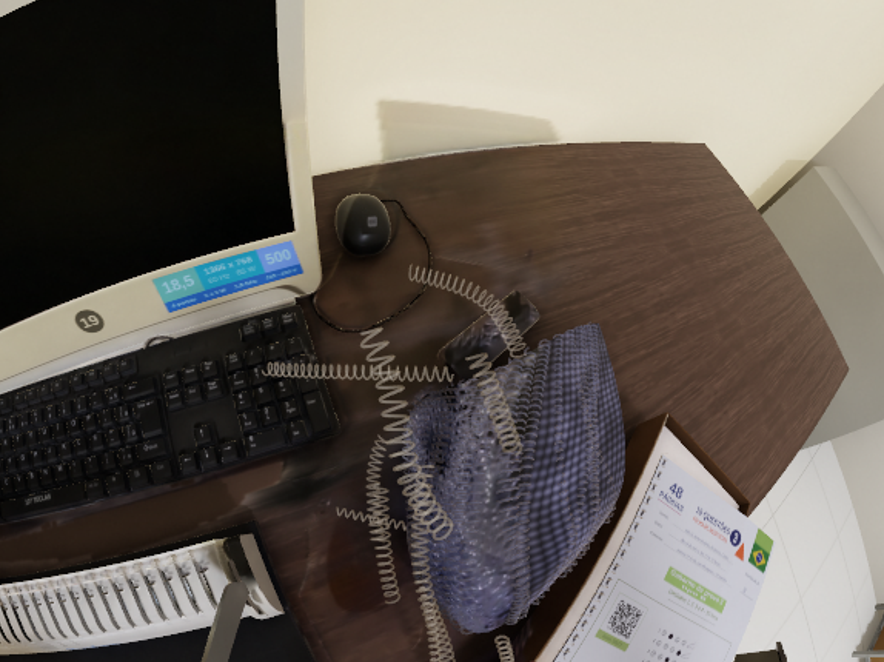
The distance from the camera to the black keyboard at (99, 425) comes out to 27.5 centimeters.
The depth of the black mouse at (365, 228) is 41.9 centimeters.
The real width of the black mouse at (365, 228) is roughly 5.6 centimeters.
